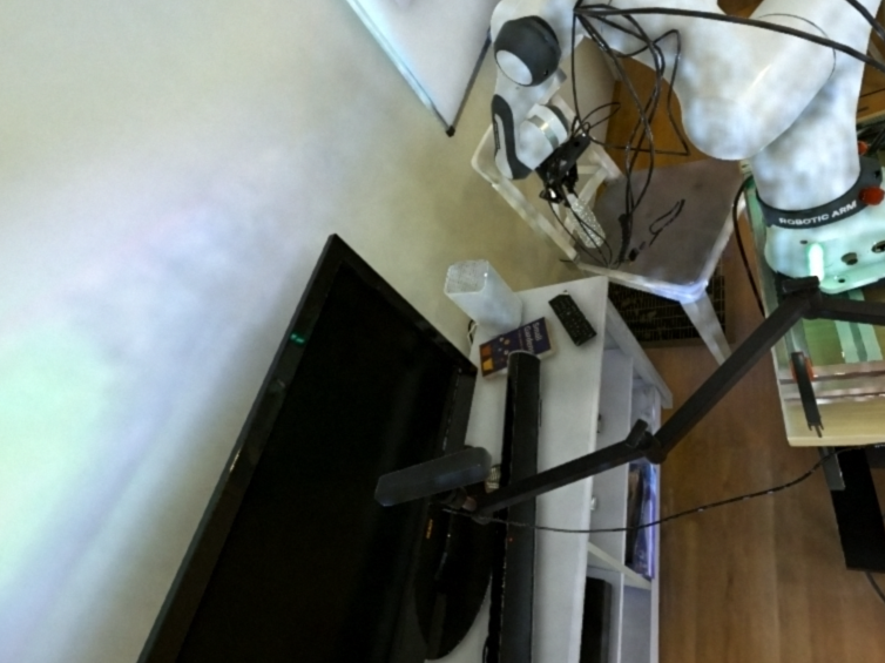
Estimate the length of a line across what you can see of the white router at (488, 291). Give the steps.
True size: about 12.5 cm
Opposite edges: (467, 313), (502, 278)
Size in pixels = sqrt((502 - 467)^2 + (313 - 278)^2) = 49 px
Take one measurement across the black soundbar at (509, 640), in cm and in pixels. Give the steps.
True size: about 7.6 cm
Opposite edges: (487, 640), (532, 641)
Size in pixels = sqrt((532 - 487)^2 + (641 - 640)^2) = 45 px
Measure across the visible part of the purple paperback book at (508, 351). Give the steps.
True size: about 19.5 cm
Opposite edges: (480, 363), (551, 334)
Size in pixels = sqrt((551 - 480)^2 + (363 - 334)^2) = 77 px
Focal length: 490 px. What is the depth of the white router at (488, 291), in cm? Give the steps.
Depth = focal length * true size / size in pixels = 490 * 12.5 / 49 = 125.0 cm
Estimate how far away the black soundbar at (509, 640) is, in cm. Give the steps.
Depth = focal length * true size / size in pixels = 490 * 7.6 / 45 = 82.8 cm
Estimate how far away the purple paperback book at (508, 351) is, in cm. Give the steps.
Depth = focal length * true size / size in pixels = 490 * 19.5 / 77 = 124.1 cm
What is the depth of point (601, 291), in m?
1.180
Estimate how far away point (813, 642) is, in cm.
108.6
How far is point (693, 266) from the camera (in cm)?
123.0
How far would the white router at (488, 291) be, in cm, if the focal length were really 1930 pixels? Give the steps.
Depth = focal length * true size / size in pixels = 1930 * 12.5 / 49 = 492.3 cm
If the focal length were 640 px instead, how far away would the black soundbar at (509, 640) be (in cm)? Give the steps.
Depth = focal length * true size / size in pixels = 640 * 7.6 / 45 = 108.1 cm
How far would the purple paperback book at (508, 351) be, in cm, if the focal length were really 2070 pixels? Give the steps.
Depth = focal length * true size / size in pixels = 2070 * 19.5 / 77 = 524.2 cm
